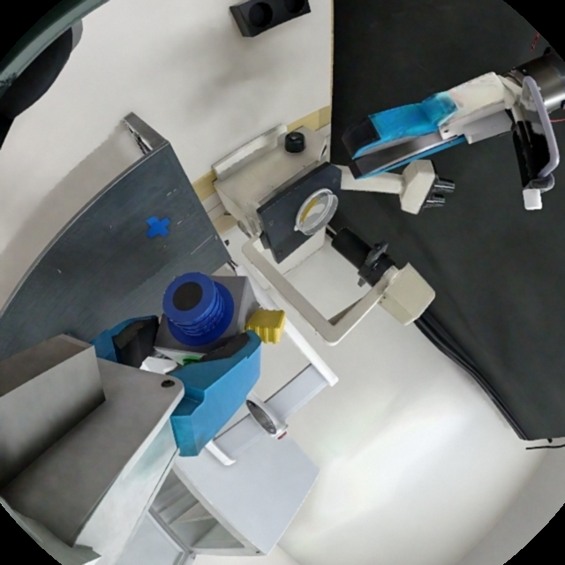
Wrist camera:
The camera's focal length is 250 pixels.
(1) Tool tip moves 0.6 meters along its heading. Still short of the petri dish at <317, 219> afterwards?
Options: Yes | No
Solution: No
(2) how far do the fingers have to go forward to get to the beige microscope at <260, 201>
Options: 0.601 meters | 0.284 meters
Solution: 0.284 meters
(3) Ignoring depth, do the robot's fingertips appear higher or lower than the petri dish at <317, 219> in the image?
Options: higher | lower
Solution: lower
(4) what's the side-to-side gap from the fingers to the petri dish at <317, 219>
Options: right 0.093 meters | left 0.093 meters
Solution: right 0.093 meters
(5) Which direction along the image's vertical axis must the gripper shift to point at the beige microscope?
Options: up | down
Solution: up
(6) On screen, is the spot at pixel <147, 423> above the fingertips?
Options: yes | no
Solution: no
